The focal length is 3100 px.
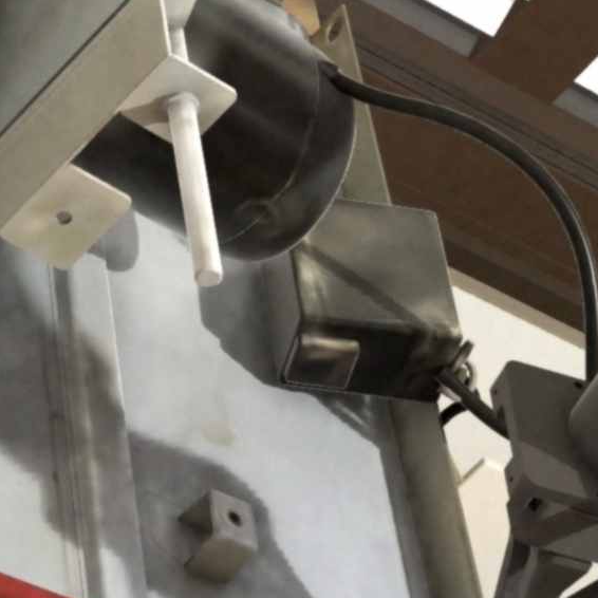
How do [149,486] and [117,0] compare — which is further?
[149,486]

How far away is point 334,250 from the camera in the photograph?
134.5 cm

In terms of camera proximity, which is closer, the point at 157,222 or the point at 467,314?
the point at 157,222

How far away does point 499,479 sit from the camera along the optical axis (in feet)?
8.683

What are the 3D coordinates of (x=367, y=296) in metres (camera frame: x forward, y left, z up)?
(1.327, -0.029, 0.001)

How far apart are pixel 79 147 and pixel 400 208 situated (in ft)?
1.141

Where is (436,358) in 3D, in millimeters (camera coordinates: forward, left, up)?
(1330, -59, -26)

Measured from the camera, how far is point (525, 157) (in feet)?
4.185

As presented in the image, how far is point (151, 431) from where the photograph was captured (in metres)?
1.251

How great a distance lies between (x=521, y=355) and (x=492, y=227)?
15.0 centimetres

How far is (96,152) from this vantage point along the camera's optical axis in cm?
122.0

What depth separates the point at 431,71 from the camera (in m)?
2.396

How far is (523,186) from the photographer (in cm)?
242.5

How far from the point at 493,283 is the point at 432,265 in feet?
3.642

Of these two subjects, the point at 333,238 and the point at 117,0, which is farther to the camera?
the point at 333,238

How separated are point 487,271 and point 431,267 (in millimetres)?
1101

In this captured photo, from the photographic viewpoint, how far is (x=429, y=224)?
1377 mm
